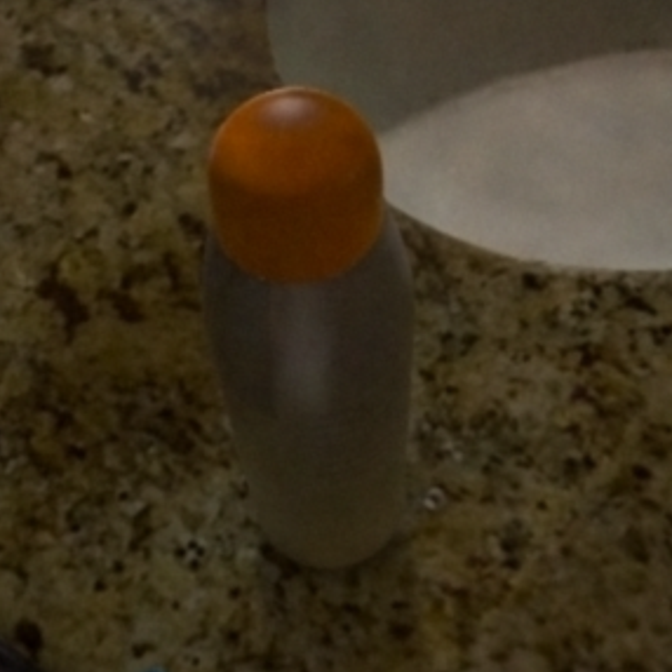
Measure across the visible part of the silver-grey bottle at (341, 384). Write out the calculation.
Physical size ≈ 4.9 cm
Endpoints: (223, 400), (411, 376)
Apparent size = sqrt((411 - 223)^2 + (400 - 376)^2) = 190 px
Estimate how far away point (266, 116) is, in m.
0.212
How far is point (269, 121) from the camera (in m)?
0.211
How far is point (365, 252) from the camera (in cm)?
22.3
